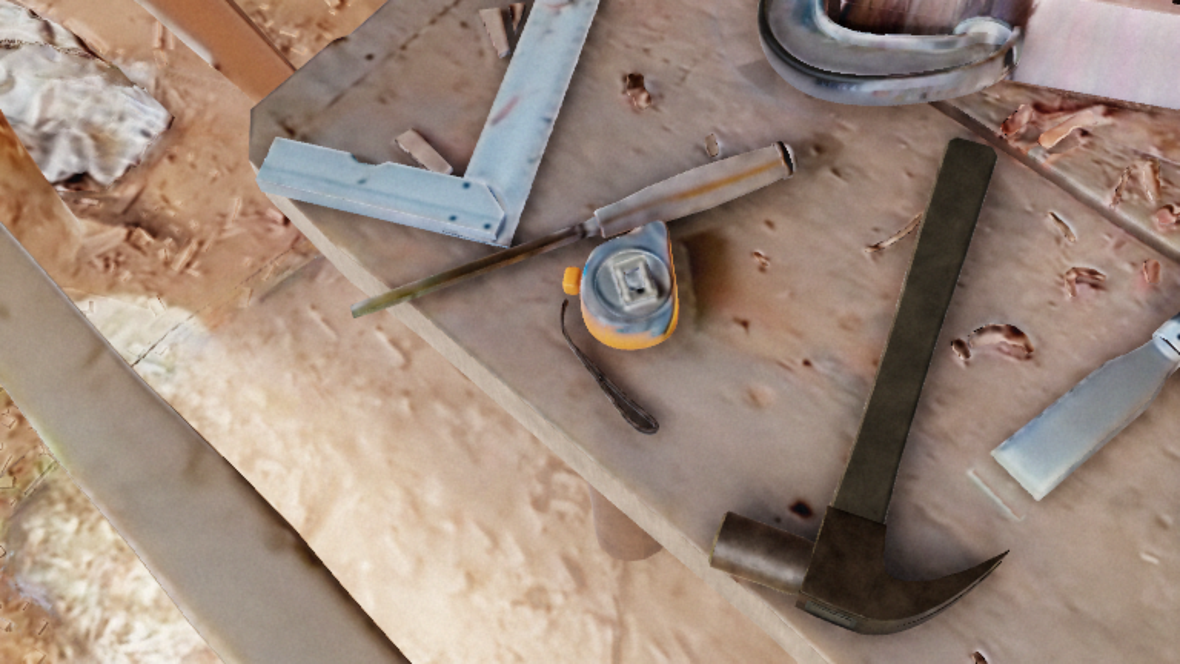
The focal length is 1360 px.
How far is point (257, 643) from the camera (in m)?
0.571
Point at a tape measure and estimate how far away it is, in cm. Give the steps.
Location: (626, 309)
Endpoints: (607, 241), (654, 343)
Size in pixels = √((654 - 607)² + (343 - 241)²) = 112 px
True size ≈ 6.1 cm
Depth = focal length × true size / size in pixels = 1360 × 6.1 / 112 = 74.1 cm
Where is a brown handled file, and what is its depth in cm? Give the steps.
Location: (675, 197)
Endpoints: (350, 305), (795, 157)
Size in pixels = √((795 - 350)² + (305 - 157)²) = 469 px
True size ≈ 26.3 cm
Depth = focal length × true size / size in pixels = 1360 × 26.3 / 469 = 76.3 cm
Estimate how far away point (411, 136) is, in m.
0.811
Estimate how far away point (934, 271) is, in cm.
72.5
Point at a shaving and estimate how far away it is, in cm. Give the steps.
Location: (1051, 134)
Endpoints: (1038, 142), (1093, 115)
Size in pixels = √((1093 - 1038)² + (142 - 115)²) = 61 px
True size ≈ 3.6 cm
Depth = focal length × true size / size in pixels = 1360 × 3.6 / 61 = 80.3 cm
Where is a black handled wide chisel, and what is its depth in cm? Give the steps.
Location: (1123, 380)
Endpoints: (1082, 379), (1122, 430)
Size in pixels = √((1122 - 1082)² + (430 - 379)²) = 65 px
True size ≈ 3.2 cm
Depth = focal length × true size / size in pixels = 1360 × 3.2 / 65 = 67.0 cm
